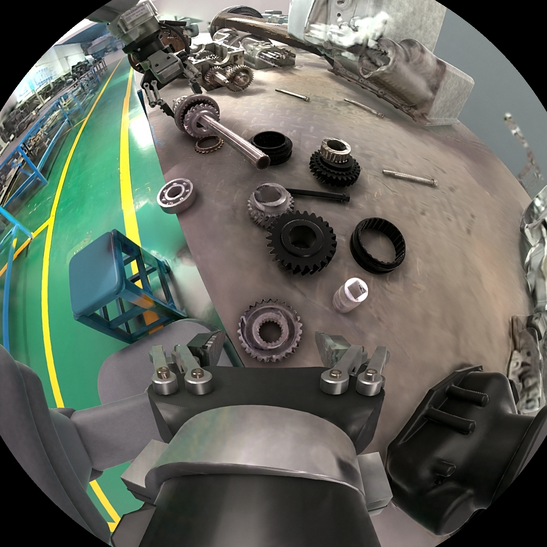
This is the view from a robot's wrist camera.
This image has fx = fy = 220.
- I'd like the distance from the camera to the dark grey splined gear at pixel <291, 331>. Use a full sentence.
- From the lens, the dark grey splined gear at pixel <291, 331> is about 191 mm away.
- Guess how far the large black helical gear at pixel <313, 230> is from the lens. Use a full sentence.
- The camera's distance to the large black helical gear at pixel <313, 230> comes out to 210 mm.
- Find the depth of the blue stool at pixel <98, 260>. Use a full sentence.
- The camera sees the blue stool at pixel <98, 260> at a depth of 538 mm.
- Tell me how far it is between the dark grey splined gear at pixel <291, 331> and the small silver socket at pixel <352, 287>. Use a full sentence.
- In the real scene, the dark grey splined gear at pixel <291, 331> and the small silver socket at pixel <352, 287> are separated by 71 mm, point to point.
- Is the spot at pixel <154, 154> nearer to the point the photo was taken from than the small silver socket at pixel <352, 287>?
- no
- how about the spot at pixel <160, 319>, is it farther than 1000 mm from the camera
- no
